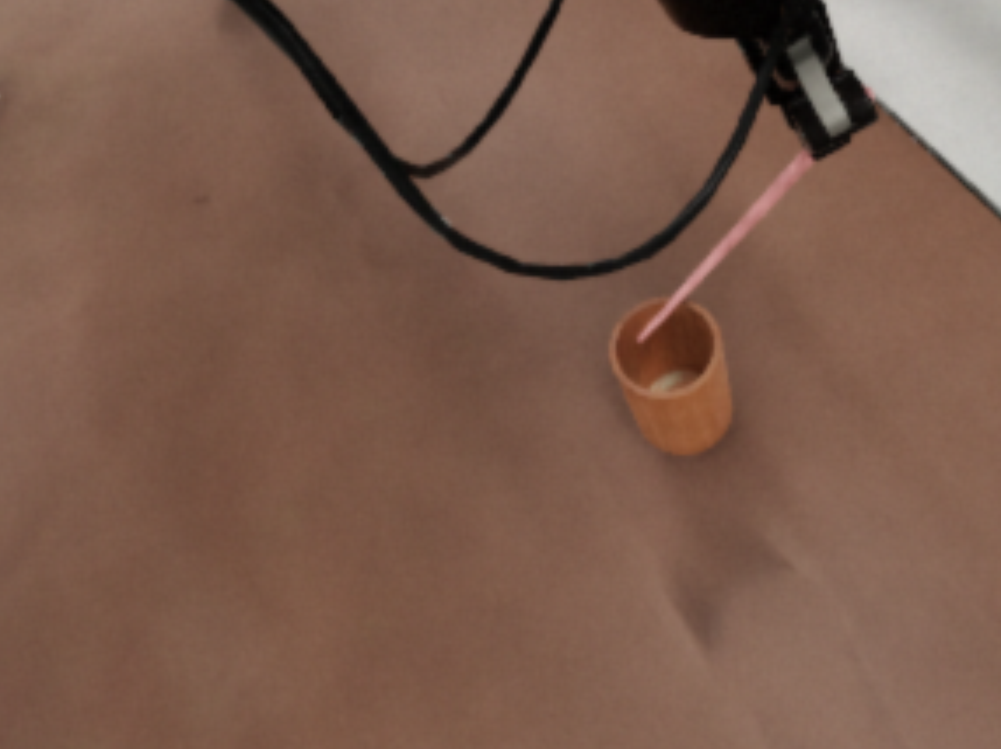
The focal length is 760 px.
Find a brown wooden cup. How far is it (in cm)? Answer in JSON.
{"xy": [677, 369], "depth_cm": 65.6}
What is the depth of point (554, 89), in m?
0.86
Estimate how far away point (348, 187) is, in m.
0.86
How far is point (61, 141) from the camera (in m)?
1.01
